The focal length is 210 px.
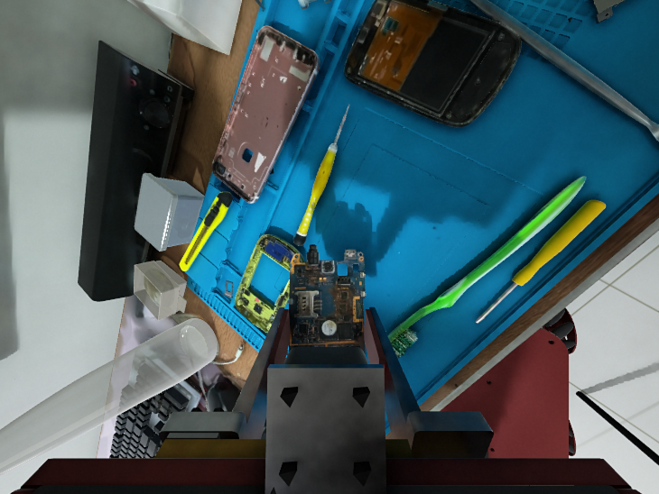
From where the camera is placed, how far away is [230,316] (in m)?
0.274

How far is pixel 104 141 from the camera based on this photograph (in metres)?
0.214

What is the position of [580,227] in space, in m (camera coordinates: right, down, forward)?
(0.152, -0.012, 0.132)

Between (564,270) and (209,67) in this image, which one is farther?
(209,67)

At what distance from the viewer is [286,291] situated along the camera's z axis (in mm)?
230

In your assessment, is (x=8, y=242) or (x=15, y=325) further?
(x=15, y=325)

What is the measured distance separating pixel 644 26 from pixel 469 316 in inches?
7.42

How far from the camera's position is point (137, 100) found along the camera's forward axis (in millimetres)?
201

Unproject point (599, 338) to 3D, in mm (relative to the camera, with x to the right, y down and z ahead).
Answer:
(968, 329, 781)

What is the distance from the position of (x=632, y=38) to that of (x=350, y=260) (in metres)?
0.196

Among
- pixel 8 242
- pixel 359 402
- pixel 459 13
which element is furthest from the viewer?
pixel 8 242

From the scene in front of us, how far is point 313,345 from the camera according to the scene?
0.479 ft

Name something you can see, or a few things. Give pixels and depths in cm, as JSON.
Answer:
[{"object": "green toothbrush", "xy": [542, 219], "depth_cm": 13.5}, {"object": "translucent bottle", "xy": [142, 367], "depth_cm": 22.1}, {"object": "pink phone housing", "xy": [264, 128], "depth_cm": 19.9}, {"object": "phone circuit board", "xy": [315, 313], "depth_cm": 14.9}, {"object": "black sound bar", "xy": [121, 145], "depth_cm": 21.2}, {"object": "phone screen assembly", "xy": [430, 78], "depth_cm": 15.0}]

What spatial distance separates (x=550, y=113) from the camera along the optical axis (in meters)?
0.135

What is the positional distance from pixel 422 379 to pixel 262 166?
0.248 meters

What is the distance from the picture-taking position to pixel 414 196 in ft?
0.560

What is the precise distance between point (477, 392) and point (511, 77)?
814 millimetres

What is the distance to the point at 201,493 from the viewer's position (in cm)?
5.3
